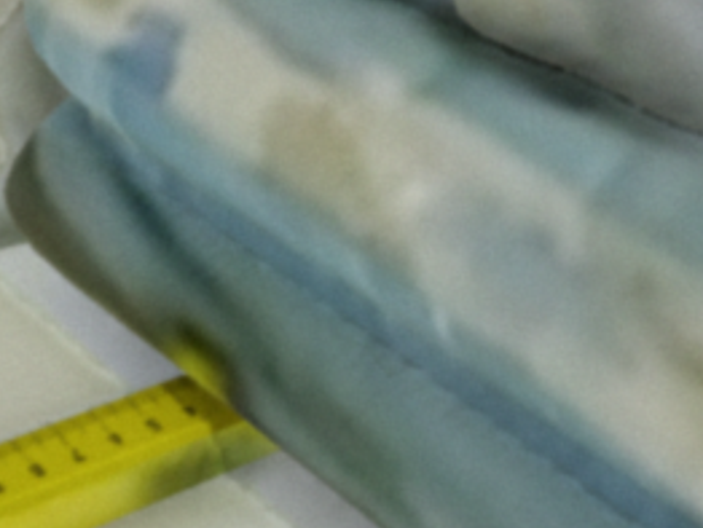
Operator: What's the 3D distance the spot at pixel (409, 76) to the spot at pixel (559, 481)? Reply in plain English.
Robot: Straight line: 3.2in.
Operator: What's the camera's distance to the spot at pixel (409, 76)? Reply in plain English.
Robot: The spot at pixel (409, 76) sits about 11.8in away.
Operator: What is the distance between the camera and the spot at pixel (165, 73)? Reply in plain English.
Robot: 12.9in from the camera.
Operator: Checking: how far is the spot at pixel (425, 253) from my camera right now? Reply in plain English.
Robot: 11.0in from the camera.
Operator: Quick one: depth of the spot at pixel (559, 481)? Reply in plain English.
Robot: Close to 11.0in.
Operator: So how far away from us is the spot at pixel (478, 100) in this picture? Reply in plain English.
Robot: Estimated at 11.5in.
